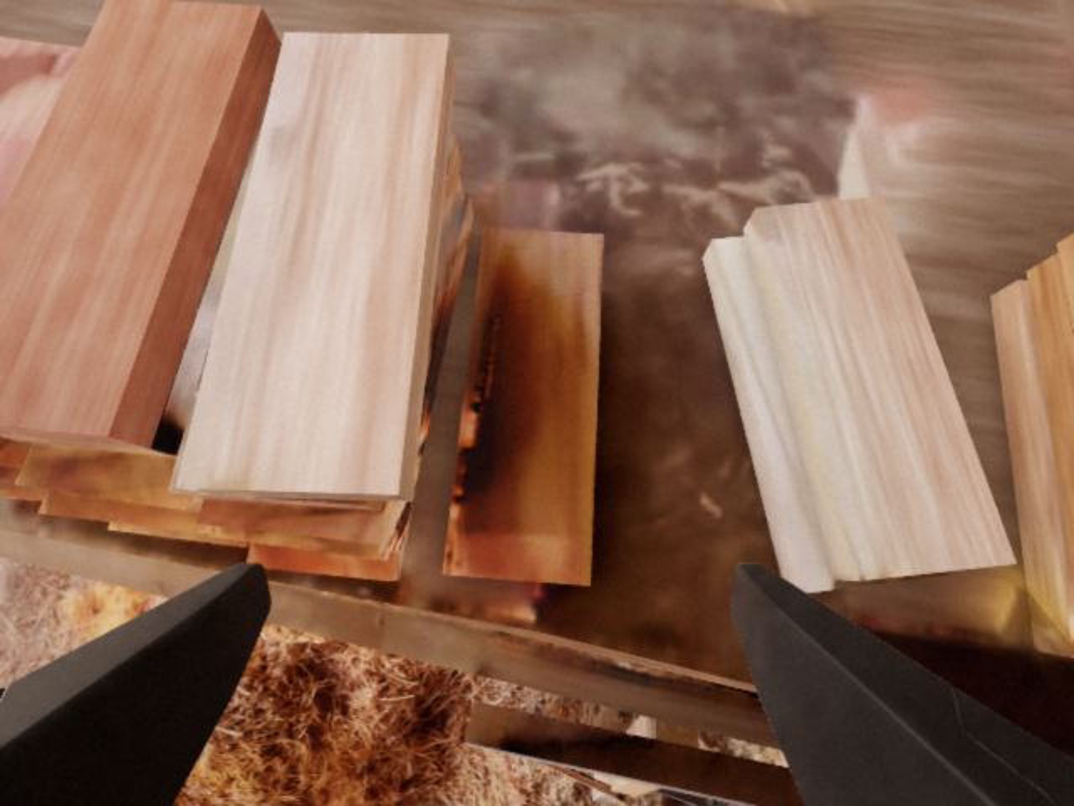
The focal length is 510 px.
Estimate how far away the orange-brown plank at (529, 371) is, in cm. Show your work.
Physical span ~ 19.6 cm
Opposite edges: (516, 580), (539, 231)
Span in pixels = sqrt((539 - 516)**2 + (580 - 231)**2) = 350 px
Depth = focal length * physical span / span in pixels = 510 * 19.6 / 350 = 28.6 cm
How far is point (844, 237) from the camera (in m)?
0.28
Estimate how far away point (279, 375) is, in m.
0.17
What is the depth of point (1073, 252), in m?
0.27
